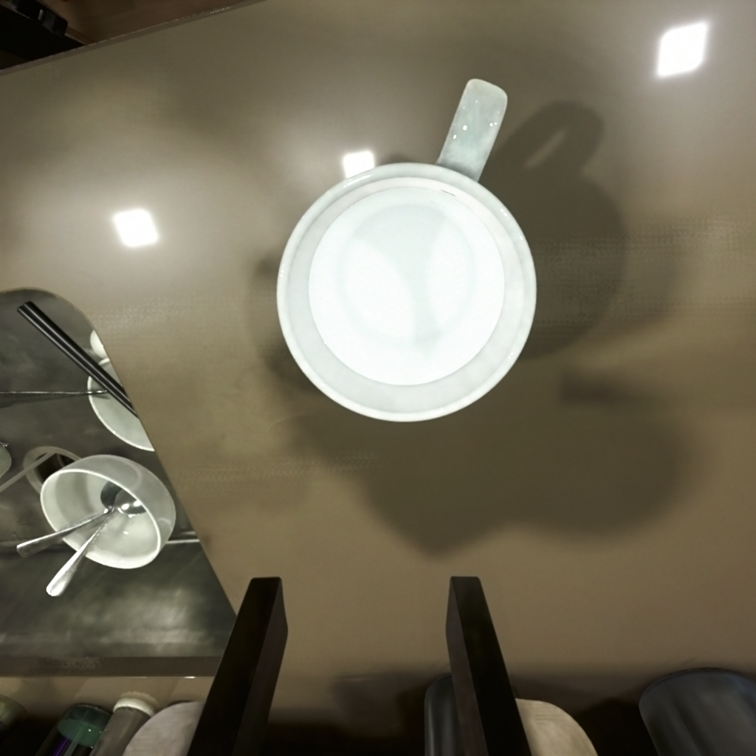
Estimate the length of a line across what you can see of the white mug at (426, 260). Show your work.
Real size ≈ 8.4 cm
Opposite edges: (358, 172), (509, 369)
Size in pixels = √((509 − 358)² + (369 − 172)²) = 248 px
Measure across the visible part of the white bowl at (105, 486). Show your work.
Real size ≈ 15.7 cm
Opposite edges: (55, 472), (164, 545)
Size in pixels = √((164 − 55)² + (545 − 472)²) = 131 px
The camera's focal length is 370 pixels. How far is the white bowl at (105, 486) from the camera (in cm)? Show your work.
Depth = focal length × real size ÷ size in pixels = 370 × 15.7 ÷ 131 = 44.3 cm
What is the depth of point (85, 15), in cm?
89.6
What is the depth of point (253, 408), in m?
0.238
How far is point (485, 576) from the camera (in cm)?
28.3
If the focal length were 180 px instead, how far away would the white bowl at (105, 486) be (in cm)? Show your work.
Depth = focal length × real size ÷ size in pixels = 180 × 15.7 ÷ 131 = 21.6 cm
